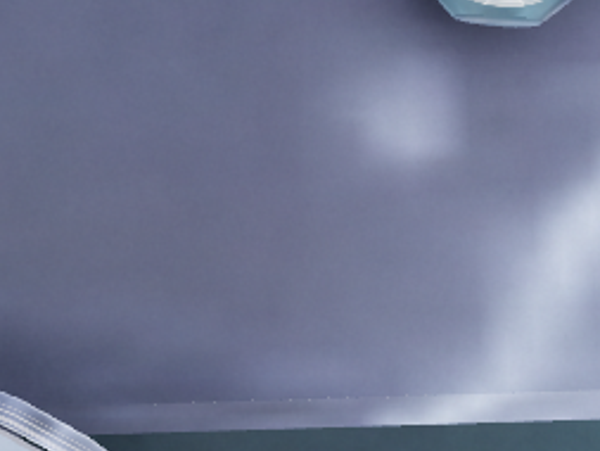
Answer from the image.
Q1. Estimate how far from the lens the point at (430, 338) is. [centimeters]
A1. Depth: 13.7cm.

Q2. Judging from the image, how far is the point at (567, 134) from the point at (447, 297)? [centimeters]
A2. Roughly 1.3cm.

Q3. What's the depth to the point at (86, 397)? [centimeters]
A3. The camera is 13.3cm from the point at (86, 397).

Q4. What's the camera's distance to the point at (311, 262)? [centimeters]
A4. Roughly 13.6cm from the viewpoint.

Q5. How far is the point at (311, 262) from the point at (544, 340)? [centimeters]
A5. Roughly 1.6cm.

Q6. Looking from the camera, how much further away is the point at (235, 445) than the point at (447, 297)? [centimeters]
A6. Close to 2.4cm.

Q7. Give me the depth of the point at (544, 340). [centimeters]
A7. Estimated at 13.8cm.

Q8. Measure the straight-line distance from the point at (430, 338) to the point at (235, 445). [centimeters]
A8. Close to 2.9cm.

